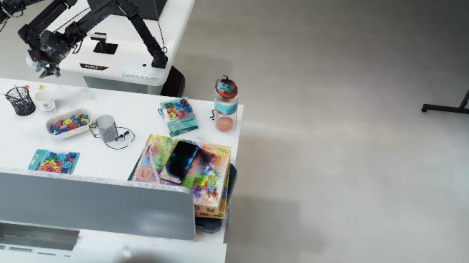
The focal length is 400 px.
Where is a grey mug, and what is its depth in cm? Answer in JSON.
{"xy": [106, 126], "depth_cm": 170.2}
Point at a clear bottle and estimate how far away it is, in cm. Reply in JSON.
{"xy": [224, 105], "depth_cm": 161.8}
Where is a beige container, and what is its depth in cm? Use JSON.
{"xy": [61, 117], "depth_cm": 169.7}
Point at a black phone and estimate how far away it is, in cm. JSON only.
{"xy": [178, 160], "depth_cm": 140.8}
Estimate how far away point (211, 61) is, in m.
3.175
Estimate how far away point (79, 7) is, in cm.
225.0
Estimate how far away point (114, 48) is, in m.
2.055
